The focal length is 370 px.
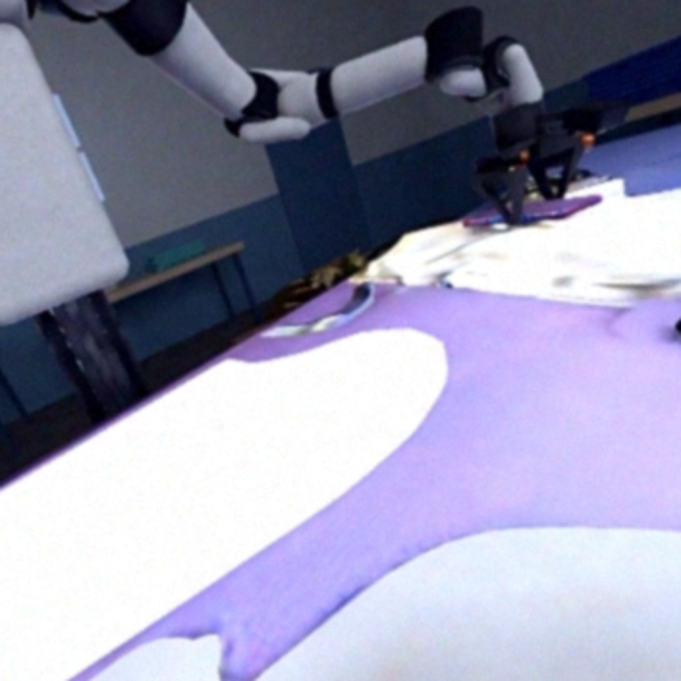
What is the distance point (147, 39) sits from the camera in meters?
0.34

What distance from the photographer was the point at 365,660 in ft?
0.48

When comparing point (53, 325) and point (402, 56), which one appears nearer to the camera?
point (53, 325)

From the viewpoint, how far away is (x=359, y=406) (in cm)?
30.4

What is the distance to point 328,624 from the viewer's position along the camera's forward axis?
0.16 m

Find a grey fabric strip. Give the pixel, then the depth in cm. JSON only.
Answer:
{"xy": [363, 301], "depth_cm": 51.7}

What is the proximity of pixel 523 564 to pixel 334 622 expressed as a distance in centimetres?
7.9

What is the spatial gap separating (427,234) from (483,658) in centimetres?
62.4

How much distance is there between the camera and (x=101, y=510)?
24.7 cm

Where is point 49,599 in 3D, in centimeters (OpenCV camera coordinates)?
(-17.6, 15.2, 18.7)

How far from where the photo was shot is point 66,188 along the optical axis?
1.086ft

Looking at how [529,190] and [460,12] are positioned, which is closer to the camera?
[460,12]

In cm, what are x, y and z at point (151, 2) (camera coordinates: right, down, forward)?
(-20.0, -34.9, 31.6)

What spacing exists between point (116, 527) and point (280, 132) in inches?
21.79

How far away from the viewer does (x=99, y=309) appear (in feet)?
1.52

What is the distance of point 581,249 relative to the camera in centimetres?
46.6

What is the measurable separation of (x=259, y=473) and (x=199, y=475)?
51mm

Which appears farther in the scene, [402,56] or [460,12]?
[402,56]
